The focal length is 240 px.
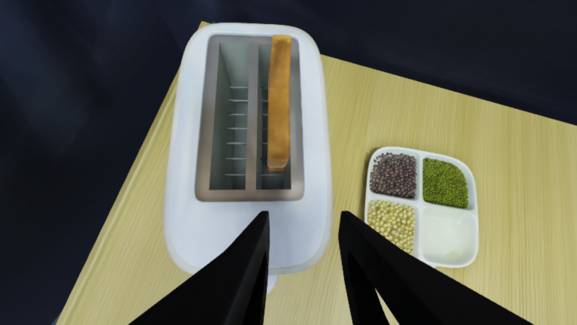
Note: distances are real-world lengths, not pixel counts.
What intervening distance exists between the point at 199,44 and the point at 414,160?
1.047 feet

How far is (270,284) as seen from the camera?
192 mm

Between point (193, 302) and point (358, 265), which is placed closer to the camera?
point (193, 302)

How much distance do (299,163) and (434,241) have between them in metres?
0.267

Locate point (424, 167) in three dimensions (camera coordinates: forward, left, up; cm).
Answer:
(35.0, -20.0, -0.7)

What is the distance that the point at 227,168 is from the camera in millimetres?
252

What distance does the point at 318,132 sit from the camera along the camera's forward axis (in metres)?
0.194

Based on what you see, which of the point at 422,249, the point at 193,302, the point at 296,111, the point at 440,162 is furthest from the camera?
the point at 440,162

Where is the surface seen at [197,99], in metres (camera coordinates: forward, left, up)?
(0.194, 0.074, 0.051)

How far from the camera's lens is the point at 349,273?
0.079 meters

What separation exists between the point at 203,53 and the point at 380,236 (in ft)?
0.679

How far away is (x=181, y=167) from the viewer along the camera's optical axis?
0.178m

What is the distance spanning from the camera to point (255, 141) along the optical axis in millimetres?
191

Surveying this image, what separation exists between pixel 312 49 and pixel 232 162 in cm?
15.4

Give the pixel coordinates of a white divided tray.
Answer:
(443, 241)

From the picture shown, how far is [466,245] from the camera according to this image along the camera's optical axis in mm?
326

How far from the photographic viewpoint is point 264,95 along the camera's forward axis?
30.1 cm

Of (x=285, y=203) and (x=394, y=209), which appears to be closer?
(x=285, y=203)
